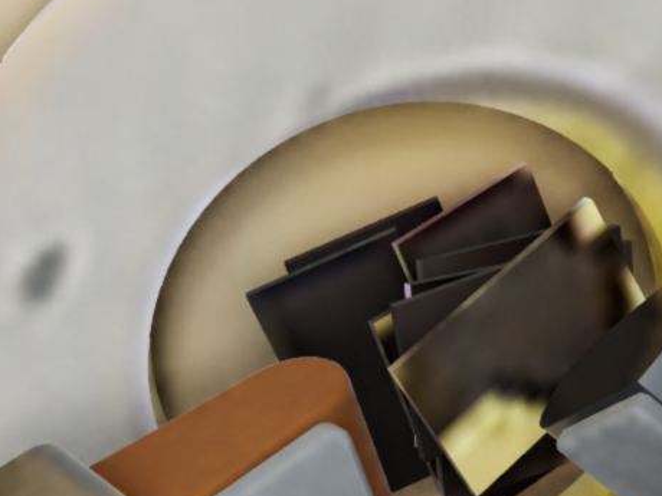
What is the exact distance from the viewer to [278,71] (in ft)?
0.557

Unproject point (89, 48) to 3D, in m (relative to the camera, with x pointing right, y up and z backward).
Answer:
(-0.029, 0.025, -0.167)

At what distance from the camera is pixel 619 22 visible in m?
0.172

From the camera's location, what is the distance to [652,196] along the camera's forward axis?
0.181m

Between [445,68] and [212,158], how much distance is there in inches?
1.28

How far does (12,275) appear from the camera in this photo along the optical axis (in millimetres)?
176

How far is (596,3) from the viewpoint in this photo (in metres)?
0.170

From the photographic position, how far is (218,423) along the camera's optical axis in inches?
6.25

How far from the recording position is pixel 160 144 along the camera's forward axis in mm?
172

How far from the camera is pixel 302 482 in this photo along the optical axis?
15.1cm

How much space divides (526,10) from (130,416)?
7.7cm

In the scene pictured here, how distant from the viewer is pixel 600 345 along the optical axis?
0.532 feet

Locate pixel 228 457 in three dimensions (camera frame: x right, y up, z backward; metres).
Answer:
(-0.012, -0.024, -0.151)

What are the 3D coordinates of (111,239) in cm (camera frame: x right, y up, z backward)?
(-2.8, 0.1, -17.5)
